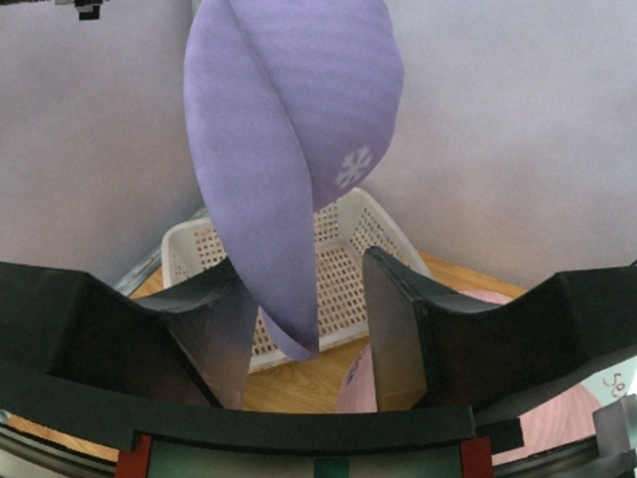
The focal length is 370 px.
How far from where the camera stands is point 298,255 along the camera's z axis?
11.7 centimetres

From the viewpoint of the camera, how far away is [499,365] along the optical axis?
1.97 inches

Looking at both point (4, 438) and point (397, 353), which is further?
point (397, 353)

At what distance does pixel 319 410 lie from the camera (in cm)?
47.2

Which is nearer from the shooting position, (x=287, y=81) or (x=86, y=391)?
(x=86, y=391)

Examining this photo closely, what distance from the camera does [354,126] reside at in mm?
153

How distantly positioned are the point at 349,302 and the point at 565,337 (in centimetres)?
57.3

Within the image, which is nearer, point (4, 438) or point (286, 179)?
point (4, 438)

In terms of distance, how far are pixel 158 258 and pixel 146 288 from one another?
117 mm

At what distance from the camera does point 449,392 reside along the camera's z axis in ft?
0.224

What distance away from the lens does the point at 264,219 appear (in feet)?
0.331

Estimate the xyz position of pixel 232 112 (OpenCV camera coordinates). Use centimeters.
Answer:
(-2.4, -3.6, 9.8)

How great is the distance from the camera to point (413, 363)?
0.083 meters

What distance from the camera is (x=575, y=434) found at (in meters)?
0.212

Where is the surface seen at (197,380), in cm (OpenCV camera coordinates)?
(-2.5, 3.0, 7.1)

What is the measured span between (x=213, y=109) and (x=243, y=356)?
0.076 metres

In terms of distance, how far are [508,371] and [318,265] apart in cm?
60.4
